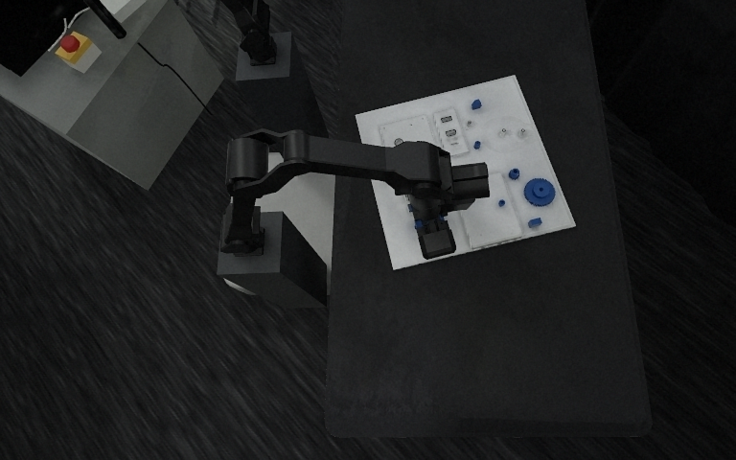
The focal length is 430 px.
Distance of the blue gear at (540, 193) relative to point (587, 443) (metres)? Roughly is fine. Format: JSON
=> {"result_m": 1.0}
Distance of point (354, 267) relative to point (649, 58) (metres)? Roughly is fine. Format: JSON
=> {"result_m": 1.3}
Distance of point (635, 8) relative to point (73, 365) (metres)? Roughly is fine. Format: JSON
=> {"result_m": 2.4}
